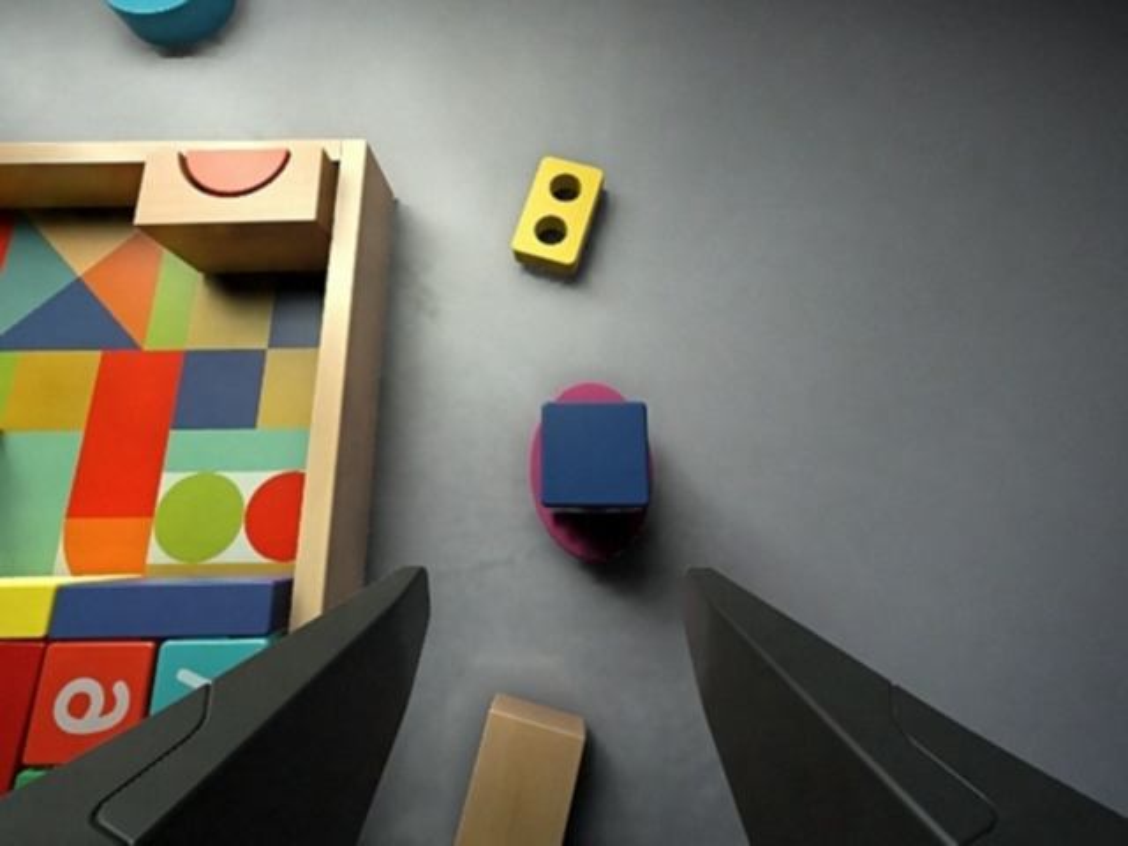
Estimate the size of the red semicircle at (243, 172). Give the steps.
Actual size ≈ 3.0 cm
Endpoints: (190, 174), (281, 172)
Apparent size = √((281 - 190)² + (174 - 172)²) = 91 px
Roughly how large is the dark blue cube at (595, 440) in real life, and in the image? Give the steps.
Actual size ≈ 3.0 cm
Endpoints: (595, 402), (595, 512)
Apparent size = 512 - 402 = 110 px
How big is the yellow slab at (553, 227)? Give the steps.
Actual size ≈ 4.5 cm
Endpoints: (540, 267), (574, 164)
Apparent size = √((574 - 540)² + (267 - 164)²) = 108 px
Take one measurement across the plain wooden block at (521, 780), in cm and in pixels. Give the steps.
Actual size ≈ 2.9 cm
Endpoints: (474, 768), (572, 794)
Apparent size = √((572 - 474)² + (794 - 768)²) = 101 px
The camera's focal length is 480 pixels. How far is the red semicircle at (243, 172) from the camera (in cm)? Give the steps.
Distance from the camera = focal length · actual size / apparent size = 480 · 3.0 / 91 = 15.8 cm
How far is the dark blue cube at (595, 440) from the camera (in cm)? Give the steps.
Distance from the camera = focal length · actual size / apparent size = 480 · 3.0 / 110 = 13.1 cm
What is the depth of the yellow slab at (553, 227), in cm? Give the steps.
Distance from the camera = focal length · actual size / apparent size = 480 · 4.5 / 108 = 20.0 cm
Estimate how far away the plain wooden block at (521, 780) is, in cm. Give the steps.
Distance from the camera = focal length · actual size / apparent size = 480 · 2.9 / 101 = 13.8 cm
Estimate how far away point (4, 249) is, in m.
0.187
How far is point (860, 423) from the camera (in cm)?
17.7
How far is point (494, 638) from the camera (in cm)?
16.0
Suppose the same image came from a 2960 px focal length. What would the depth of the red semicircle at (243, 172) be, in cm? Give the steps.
Distance from the camera = focal length · actual size / apparent size = 2960 · 3.0 / 91 = 97.6 cm
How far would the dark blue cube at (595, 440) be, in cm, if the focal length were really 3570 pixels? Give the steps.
Distance from the camera = focal length · actual size / apparent size = 3570 · 3.0 / 110 = 97.4 cm
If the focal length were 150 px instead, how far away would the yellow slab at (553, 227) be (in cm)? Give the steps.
Distance from the camera = focal length · actual size / apparent size = 150 · 4.5 / 108 = 6.2 cm
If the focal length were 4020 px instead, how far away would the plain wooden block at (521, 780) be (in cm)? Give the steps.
Distance from the camera = focal length · actual size / apparent size = 4020 · 2.9 / 101 = 115.4 cm
